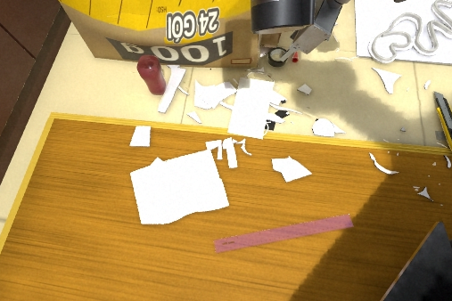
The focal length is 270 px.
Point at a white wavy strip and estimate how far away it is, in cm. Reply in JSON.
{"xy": [378, 46], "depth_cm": 75.2}
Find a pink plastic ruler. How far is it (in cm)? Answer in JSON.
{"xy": [314, 228], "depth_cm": 60.3}
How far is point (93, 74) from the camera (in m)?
0.829
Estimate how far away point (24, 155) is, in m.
0.748
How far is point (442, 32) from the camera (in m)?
0.749
